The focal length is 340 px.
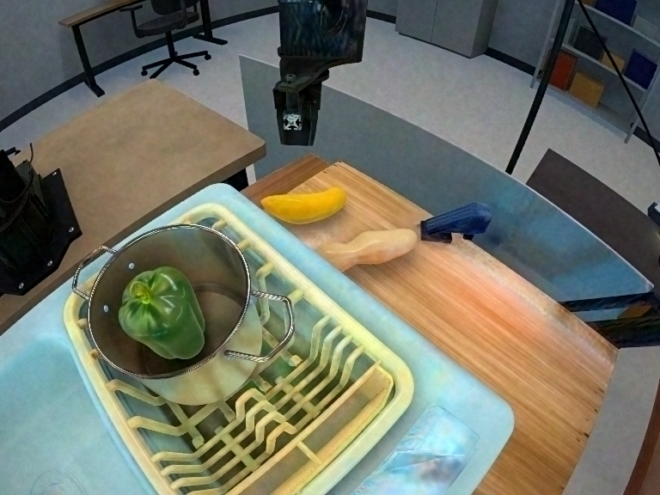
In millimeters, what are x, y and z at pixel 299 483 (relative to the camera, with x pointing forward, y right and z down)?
(123, -13, 102)

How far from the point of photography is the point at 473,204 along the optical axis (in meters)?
0.305

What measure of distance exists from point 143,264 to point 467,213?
272mm

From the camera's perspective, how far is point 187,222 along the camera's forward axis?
0.216m

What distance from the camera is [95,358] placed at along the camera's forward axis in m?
0.153

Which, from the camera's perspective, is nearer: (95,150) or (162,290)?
(162,290)

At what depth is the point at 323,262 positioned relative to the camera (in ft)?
0.680

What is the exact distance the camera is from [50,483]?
147 mm

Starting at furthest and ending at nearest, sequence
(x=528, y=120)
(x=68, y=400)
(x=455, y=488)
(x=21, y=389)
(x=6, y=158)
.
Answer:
(x=528, y=120) → (x=6, y=158) → (x=68, y=400) → (x=21, y=389) → (x=455, y=488)

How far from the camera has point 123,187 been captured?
407 millimetres

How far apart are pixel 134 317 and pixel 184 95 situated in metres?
0.560

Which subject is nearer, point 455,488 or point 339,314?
point 455,488

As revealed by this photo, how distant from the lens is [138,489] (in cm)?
15.9

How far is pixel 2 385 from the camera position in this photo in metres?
0.145

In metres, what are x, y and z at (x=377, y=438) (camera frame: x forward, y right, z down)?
(0.136, 0.021, 0.085)

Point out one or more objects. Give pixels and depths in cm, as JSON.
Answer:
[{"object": "yellow dish rack", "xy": [292, 464], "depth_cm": 16.0}, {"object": "elongated lumpy food", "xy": [339, 253], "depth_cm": 28.1}, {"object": "yellow banana", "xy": [286, 208], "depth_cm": 31.5}, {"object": "green bell pepper", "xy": [151, 309], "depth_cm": 16.4}]

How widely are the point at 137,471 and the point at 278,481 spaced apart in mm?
74

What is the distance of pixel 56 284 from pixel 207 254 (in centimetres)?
26.8
